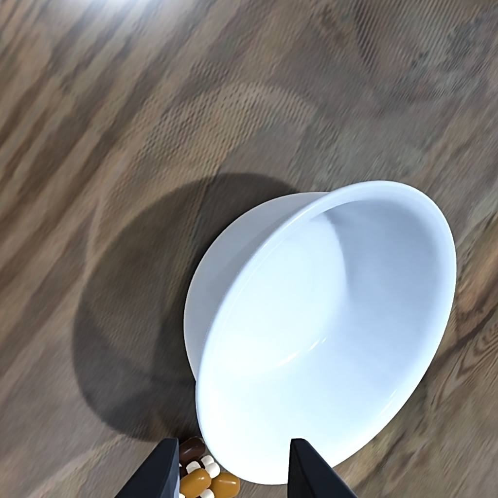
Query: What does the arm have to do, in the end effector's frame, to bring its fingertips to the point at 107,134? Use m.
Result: left by 0.039 m, then up by 0.048 m, then forward by 0.093 m
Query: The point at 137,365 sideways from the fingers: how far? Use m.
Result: left by 0.037 m
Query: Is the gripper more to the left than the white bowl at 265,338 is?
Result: yes
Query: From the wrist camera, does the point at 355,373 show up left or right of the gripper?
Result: right
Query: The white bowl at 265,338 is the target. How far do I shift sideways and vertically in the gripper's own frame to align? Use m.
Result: right by 0.014 m, then down by 0.045 m
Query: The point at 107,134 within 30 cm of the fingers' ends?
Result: yes
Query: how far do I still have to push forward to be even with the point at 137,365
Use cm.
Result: 10.0 cm
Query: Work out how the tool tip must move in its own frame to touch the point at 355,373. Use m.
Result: right by 0.053 m, then down by 0.060 m, then forward by 0.119 m
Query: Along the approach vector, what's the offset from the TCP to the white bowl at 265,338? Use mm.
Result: 123 mm
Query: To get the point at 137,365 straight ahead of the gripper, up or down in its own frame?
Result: down
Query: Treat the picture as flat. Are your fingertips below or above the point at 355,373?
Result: below
